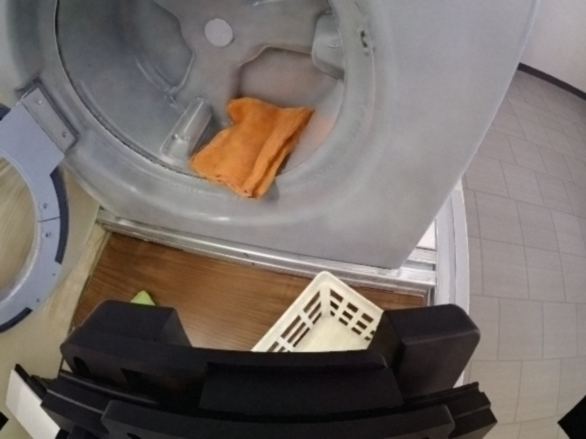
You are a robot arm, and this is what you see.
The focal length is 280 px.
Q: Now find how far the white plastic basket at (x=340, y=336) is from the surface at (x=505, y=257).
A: 1.347 m
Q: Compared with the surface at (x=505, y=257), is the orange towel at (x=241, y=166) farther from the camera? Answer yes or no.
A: no
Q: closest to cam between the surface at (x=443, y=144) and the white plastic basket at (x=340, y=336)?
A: the surface at (x=443, y=144)
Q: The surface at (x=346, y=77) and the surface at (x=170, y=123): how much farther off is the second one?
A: 0.132 m
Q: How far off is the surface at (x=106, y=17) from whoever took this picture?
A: 0.161 m
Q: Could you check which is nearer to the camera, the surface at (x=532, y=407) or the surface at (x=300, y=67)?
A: the surface at (x=300, y=67)
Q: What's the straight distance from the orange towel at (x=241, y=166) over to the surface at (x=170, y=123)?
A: 0.107 m
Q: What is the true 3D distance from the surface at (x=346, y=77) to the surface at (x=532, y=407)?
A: 1.560 m
